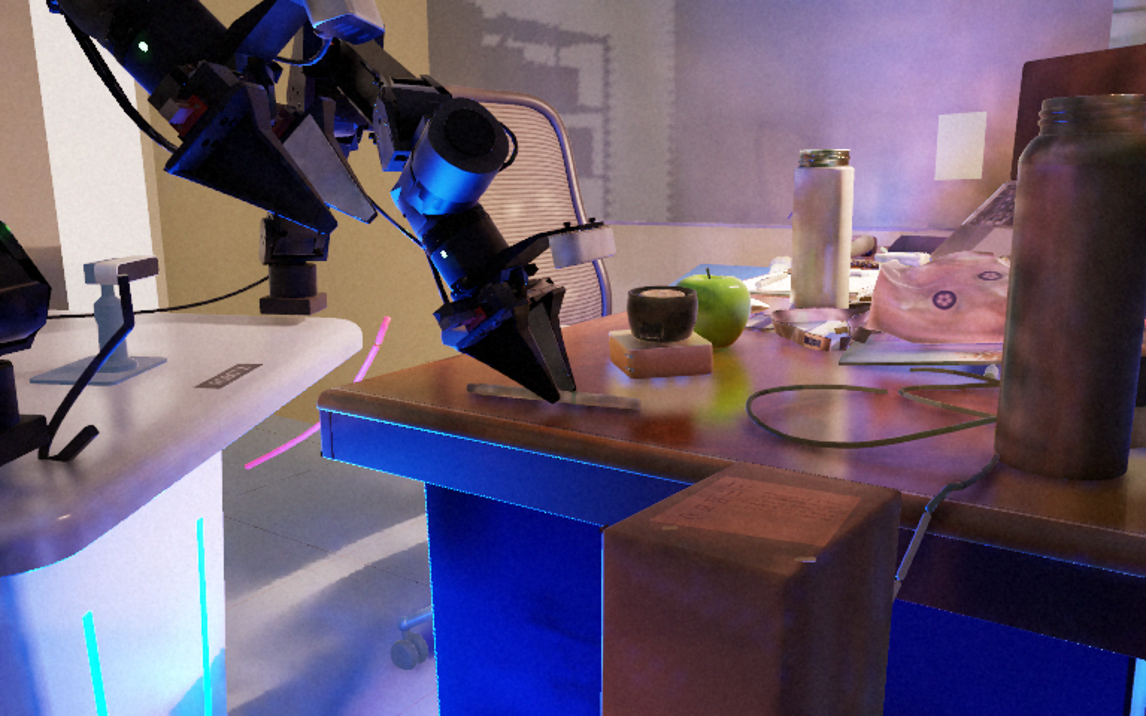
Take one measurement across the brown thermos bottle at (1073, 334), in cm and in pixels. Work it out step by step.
True size: about 21.1 cm
Edges: (1061, 478), (1094, 95)
Size in pixels = sqrt((1094 - 1061)^2 + (478 - 95)^2) = 384 px
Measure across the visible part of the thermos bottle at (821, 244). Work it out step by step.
True size: about 17.3 cm
Edges: (820, 306), (824, 149)
Size in pixels = sqrt((824 - 820)^2 + (306 - 149)^2) = 157 px
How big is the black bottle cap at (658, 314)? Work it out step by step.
True size: about 6.1 cm
Edges: (626, 314), (696, 314)
Size in pixels = 696 - 626 = 70 px
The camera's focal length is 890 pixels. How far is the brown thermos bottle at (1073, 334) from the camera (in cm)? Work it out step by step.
Depth = focal length * true size / size in pixels = 890 * 21.1 / 384 = 48.9 cm
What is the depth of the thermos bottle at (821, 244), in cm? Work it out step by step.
Depth = focal length * true size / size in pixels = 890 * 17.3 / 157 = 98.1 cm
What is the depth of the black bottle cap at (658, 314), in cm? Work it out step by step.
Depth = focal length * true size / size in pixels = 890 * 6.1 / 70 = 77.6 cm
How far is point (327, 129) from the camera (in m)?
0.550
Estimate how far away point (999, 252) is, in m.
1.465
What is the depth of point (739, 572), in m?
0.338
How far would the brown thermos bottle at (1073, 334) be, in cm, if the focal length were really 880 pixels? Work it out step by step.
Depth = focal length * true size / size in pixels = 880 * 21.1 / 384 = 48.4 cm
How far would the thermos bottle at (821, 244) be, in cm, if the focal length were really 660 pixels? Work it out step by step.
Depth = focal length * true size / size in pixels = 660 * 17.3 / 157 = 72.7 cm
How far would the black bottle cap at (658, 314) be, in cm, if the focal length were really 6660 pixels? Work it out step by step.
Depth = focal length * true size / size in pixels = 6660 * 6.1 / 70 = 580.4 cm
